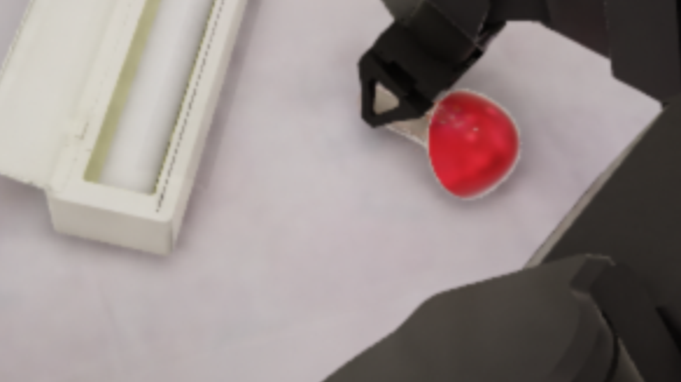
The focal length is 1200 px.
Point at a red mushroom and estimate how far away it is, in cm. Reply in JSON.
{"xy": [467, 119], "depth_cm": 96.9}
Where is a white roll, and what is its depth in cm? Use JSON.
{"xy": [120, 157], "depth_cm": 92.6}
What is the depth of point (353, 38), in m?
1.09
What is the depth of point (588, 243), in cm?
43.0
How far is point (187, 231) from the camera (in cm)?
96.7
